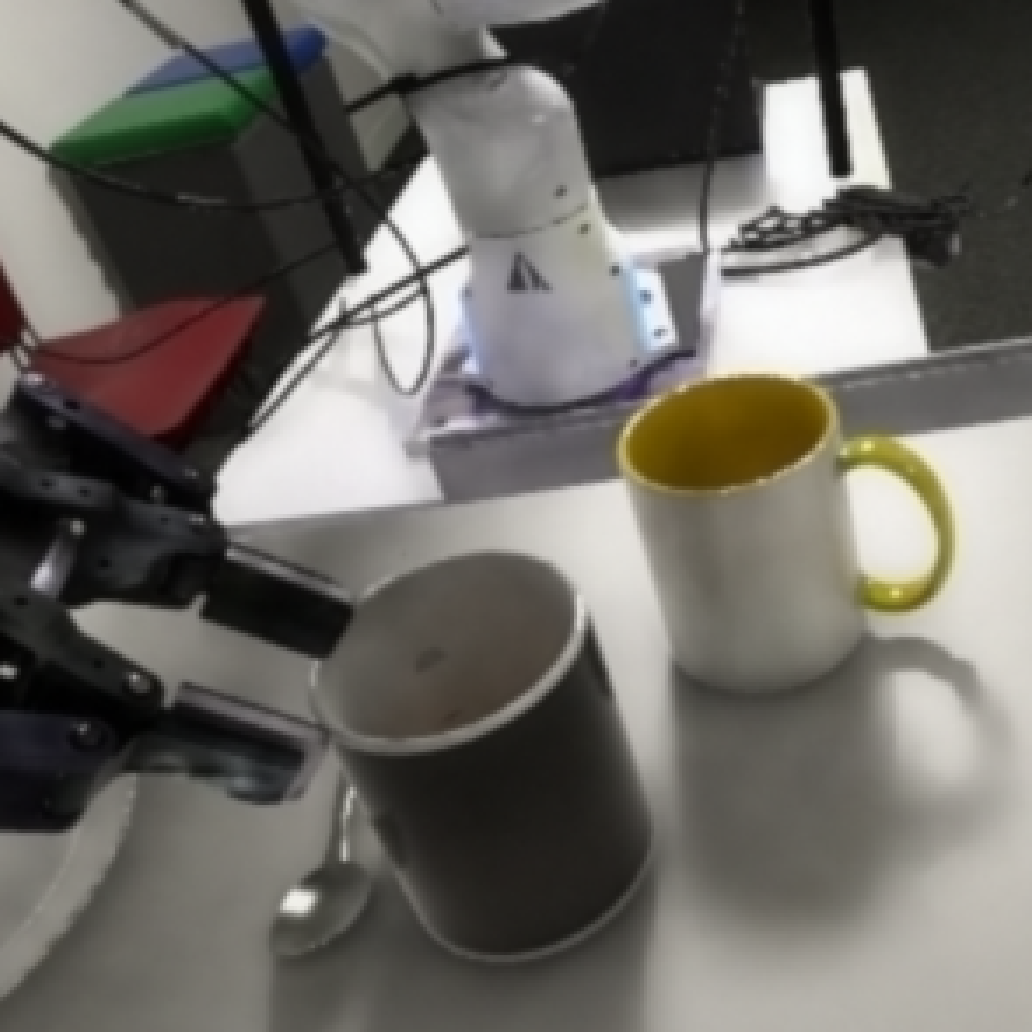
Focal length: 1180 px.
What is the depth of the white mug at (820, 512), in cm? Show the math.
Actual size ≈ 11.1 cm
Opposite edges: (647, 561), (940, 479)
Size in pixels = √((940 - 647)² + (561 - 479)²) = 304 px
Depth = focal length × actual size / size in pixels = 1180 × 11.1 / 304 = 43.1 cm
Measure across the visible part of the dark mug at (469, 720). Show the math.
Actual size ≈ 13.0 cm
Opposite edges: (418, 566), (547, 954)
Size in pixels = √((547 - 418)² + (954 - 566)²) = 409 px
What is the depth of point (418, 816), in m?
0.338
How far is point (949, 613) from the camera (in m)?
0.466
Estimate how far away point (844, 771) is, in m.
0.412
